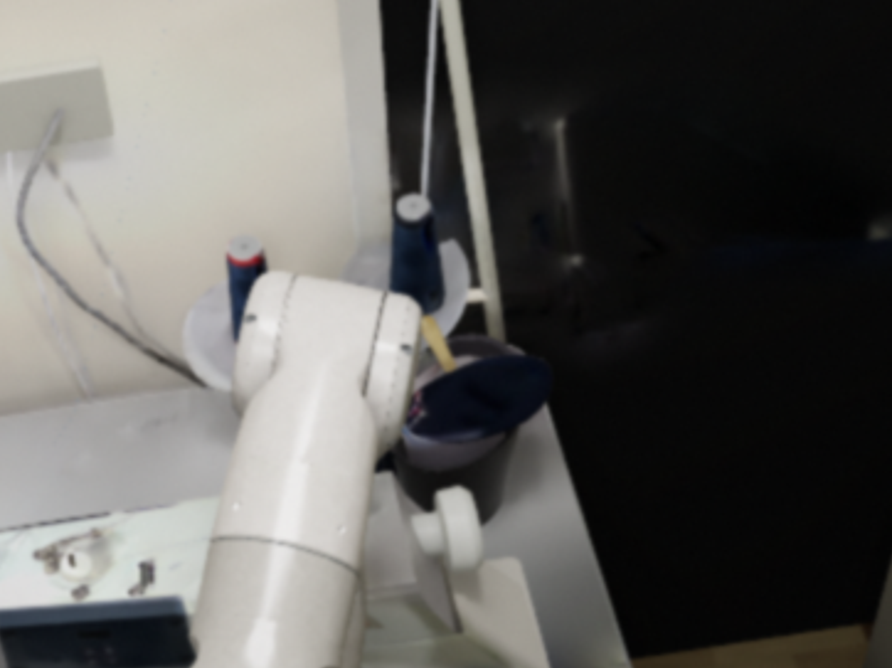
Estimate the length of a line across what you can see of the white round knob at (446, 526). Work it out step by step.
Actual size ≈ 6.9 cm
Endpoints: (438, 490), (458, 574)
Apparent size = sqrt((458 - 438)^2 + (574 - 490)^2) = 86 px
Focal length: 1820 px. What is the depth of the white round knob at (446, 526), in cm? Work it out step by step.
Distance from the camera = focal length * actual size / apparent size = 1820 * 6.9 / 86 = 146.0 cm
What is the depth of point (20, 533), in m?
1.500
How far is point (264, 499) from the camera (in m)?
1.079
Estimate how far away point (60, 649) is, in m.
1.474
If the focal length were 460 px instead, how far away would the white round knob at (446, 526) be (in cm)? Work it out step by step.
Distance from the camera = focal length * actual size / apparent size = 460 * 6.9 / 86 = 36.9 cm
